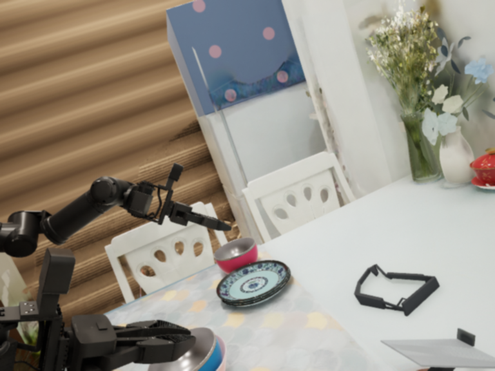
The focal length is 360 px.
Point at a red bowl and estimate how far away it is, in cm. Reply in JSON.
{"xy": [231, 250], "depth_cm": 106.7}
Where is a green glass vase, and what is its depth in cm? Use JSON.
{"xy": [423, 174], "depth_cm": 114.3}
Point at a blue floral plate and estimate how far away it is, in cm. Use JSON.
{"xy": [270, 272], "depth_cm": 90.9}
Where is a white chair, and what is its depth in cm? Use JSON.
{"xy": [269, 187], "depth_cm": 129.0}
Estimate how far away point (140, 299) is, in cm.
105.9
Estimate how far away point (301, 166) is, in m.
1.320
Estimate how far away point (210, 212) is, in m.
1.253
